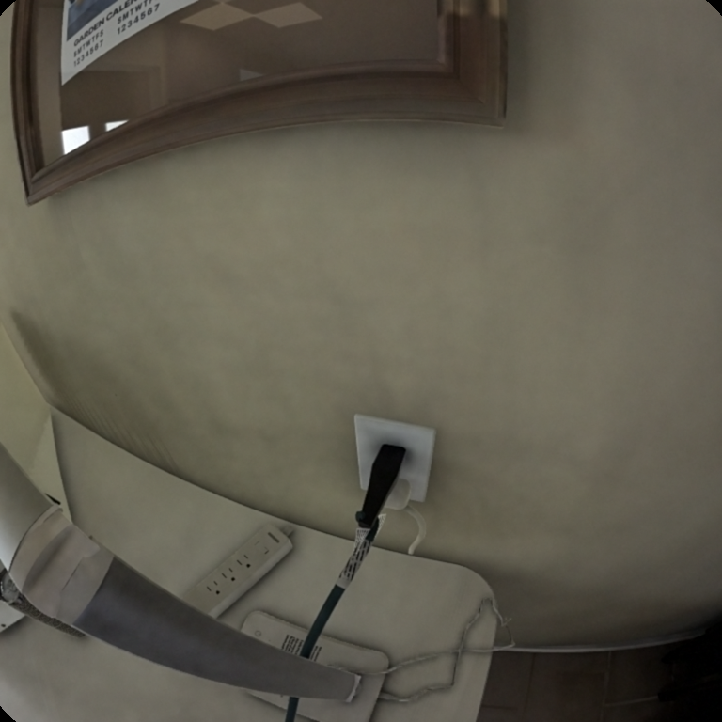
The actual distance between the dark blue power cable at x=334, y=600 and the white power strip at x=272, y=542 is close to 22.7 centimetres.
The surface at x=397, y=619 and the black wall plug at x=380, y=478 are 24.4 centimetres apart.
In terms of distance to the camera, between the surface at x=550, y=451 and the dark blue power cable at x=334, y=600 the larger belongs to the surface at x=550, y=451.
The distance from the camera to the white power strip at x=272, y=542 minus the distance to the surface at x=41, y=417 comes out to -12.2 centimetres.
